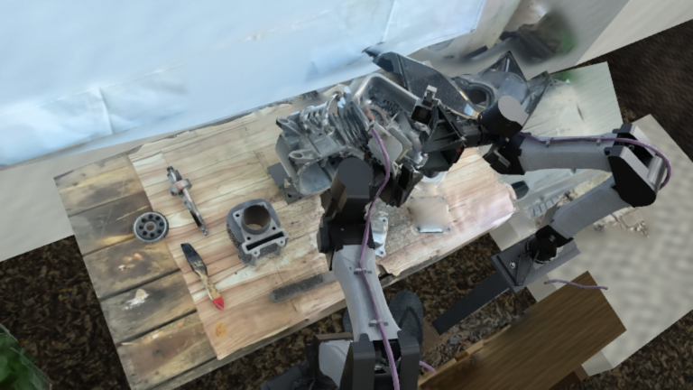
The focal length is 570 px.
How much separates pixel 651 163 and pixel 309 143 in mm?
643

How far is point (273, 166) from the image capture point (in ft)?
4.31

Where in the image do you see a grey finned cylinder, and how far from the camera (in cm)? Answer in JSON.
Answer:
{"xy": [247, 210], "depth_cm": 116.7}

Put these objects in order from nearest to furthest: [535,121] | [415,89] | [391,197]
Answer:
1. [391,197]
2. [415,89]
3. [535,121]

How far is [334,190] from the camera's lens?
0.89 m

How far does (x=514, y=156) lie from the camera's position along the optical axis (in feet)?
3.71

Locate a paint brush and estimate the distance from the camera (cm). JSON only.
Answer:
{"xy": [193, 261], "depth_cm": 116.1}

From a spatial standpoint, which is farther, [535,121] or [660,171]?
[535,121]

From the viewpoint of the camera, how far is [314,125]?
1184 mm

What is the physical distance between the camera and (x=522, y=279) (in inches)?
51.97

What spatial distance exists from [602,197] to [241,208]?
2.361 ft

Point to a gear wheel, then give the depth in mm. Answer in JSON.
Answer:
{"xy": [139, 223], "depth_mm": 1174}

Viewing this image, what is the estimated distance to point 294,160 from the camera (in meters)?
1.10

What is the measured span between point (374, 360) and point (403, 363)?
41mm

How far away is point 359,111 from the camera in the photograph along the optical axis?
1.23 metres

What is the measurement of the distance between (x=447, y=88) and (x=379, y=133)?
2.238 feet

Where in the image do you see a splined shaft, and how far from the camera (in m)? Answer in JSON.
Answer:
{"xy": [182, 191], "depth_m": 1.204}

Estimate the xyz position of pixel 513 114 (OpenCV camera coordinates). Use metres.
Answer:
(0.321, -0.155, 1.087)

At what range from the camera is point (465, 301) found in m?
1.67

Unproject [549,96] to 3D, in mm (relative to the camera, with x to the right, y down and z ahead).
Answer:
(661, -321, 1838)

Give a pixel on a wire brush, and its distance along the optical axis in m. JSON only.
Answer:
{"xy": [276, 295], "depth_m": 1.144}

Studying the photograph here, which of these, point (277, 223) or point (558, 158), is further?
point (277, 223)
